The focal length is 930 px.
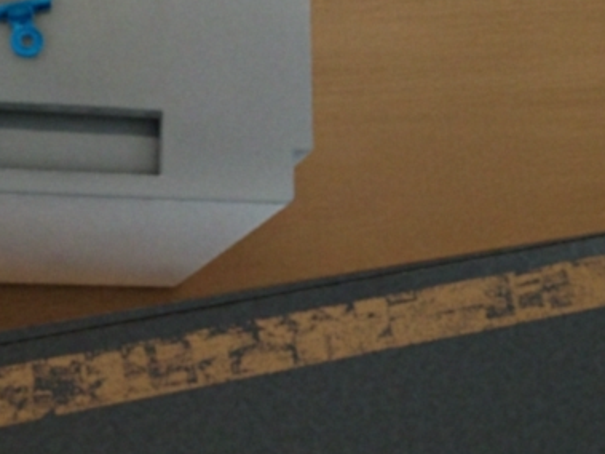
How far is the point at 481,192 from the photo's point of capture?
1.42 m

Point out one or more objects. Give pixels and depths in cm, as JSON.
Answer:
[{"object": "blue clip magnet", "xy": [23, 29], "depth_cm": 68.5}, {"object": "toy fridge", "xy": [177, 163], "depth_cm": 70.3}]

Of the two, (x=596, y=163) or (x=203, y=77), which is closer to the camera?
(x=203, y=77)

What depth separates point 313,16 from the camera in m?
1.39

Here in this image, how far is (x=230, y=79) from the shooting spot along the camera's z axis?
28.63 inches

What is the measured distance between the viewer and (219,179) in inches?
27.96

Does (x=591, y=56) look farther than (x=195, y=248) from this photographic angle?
Yes

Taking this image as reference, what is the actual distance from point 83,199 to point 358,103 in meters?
0.76

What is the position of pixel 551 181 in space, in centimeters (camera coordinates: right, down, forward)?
(37.3, -6.9, 145.8)

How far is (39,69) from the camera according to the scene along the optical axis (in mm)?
686

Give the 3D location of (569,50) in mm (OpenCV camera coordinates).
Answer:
(412, -275, 1506)

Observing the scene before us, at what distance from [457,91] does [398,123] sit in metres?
0.11

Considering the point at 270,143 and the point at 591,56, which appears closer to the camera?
the point at 270,143

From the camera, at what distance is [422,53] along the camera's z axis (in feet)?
4.70

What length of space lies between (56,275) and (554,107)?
80.8 cm

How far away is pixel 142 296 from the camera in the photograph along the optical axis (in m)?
1.25

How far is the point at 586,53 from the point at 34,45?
1057mm

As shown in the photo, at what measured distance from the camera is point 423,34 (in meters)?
1.44
